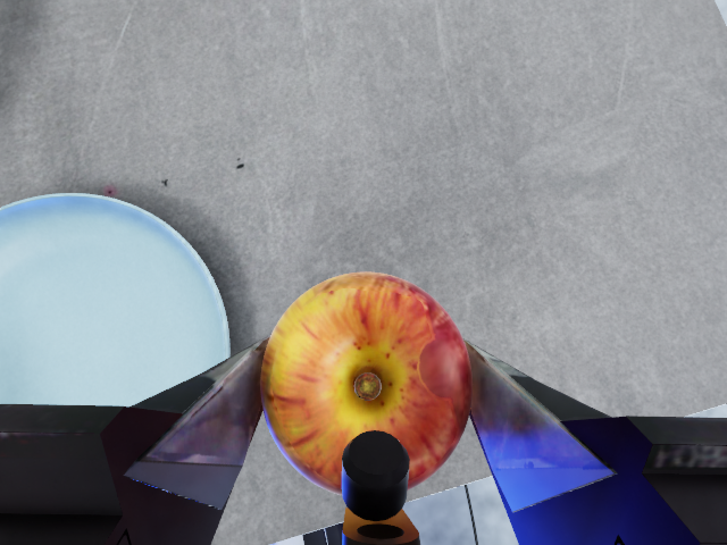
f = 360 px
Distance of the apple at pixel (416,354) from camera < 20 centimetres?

Yes

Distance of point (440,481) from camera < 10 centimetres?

No

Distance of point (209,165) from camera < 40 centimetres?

Yes

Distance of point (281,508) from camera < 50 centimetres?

Yes

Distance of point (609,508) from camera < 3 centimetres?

No

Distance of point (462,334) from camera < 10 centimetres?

No

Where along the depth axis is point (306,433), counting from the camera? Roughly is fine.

10 centimetres

